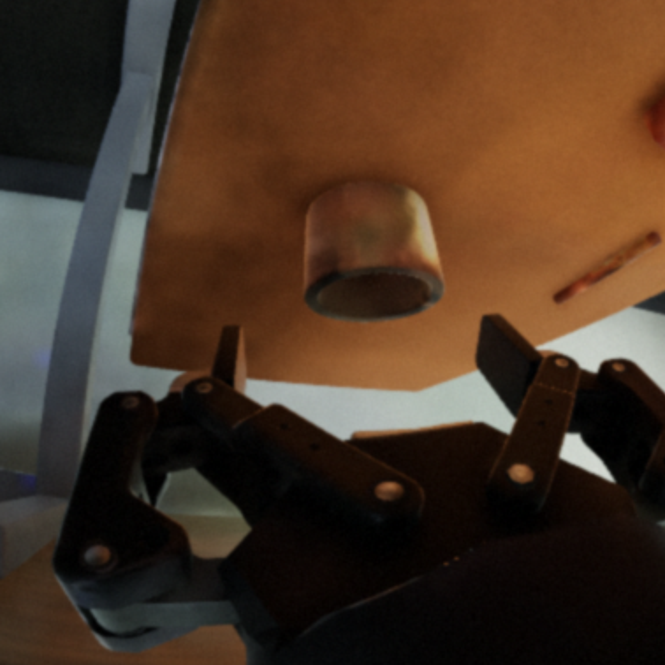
the pen at [653, 241] camera distance ... 21.6cm
fingertips to the spot at pixel [224, 312] ... 18.3cm
the pen at [653, 241] lateral side relative to the gripper ... Right
lateral gap from the jaws to the spot at pixel [634, 275] ... 23.1cm right
the spot at pixel [340, 310] distance (gripper tips) ... 5.0cm
gripper-frame up/down to the pen at [653, 241] ... 2.4cm up
